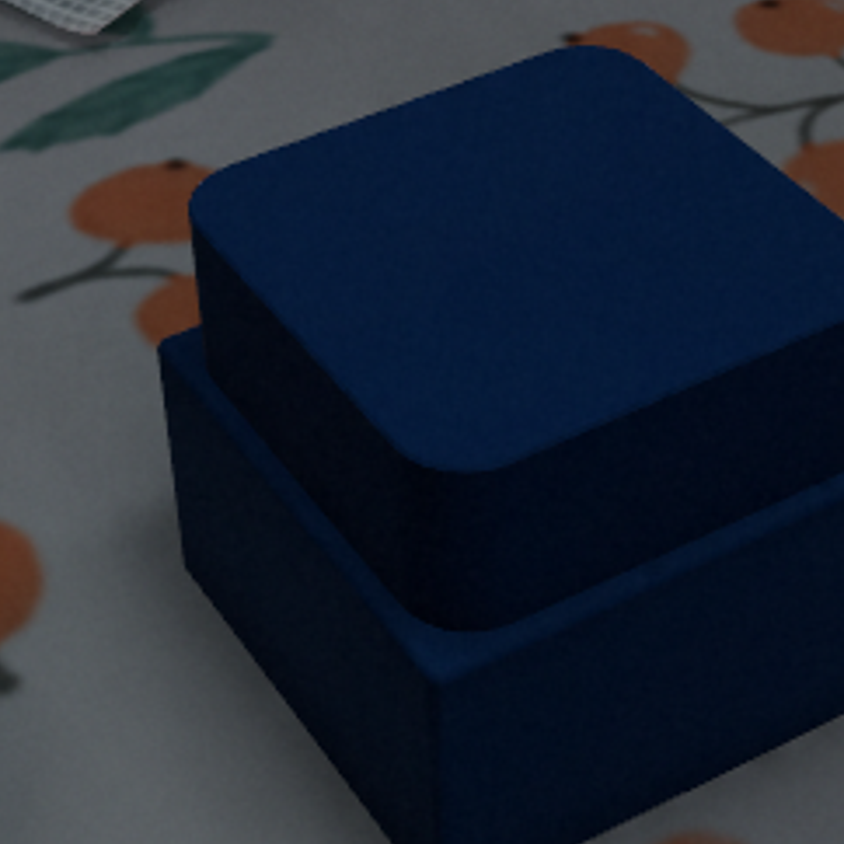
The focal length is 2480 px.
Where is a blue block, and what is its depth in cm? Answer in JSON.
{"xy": [612, 350], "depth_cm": 24.6}
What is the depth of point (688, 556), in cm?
25.4
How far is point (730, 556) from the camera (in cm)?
25.6
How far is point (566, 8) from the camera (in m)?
0.408
